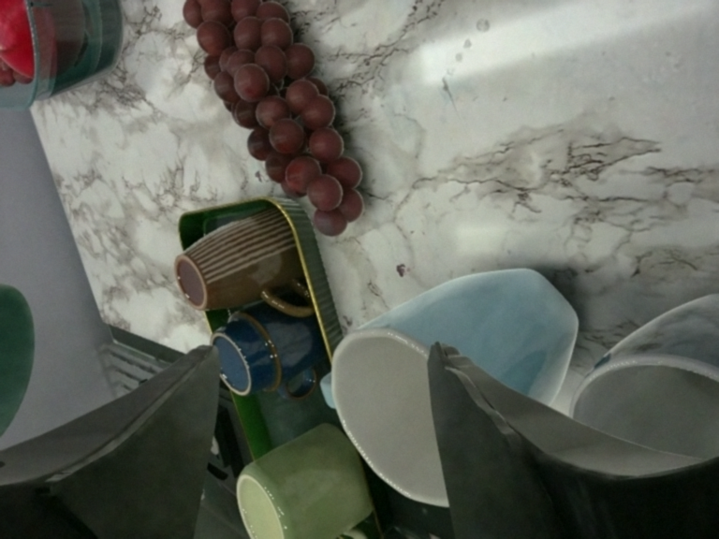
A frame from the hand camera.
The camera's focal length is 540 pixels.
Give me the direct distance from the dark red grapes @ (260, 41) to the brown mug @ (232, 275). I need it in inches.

Straight line: 6.0 in.

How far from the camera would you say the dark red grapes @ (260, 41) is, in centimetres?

It's 33.7 cm away.

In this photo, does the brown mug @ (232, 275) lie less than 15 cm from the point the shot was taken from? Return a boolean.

False

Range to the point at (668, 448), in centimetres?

21.6 cm, roughly.

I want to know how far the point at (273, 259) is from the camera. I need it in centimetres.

Looks like 38.9 cm.

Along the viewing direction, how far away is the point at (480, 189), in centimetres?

The point at (480, 189) sits about 29.4 cm away.

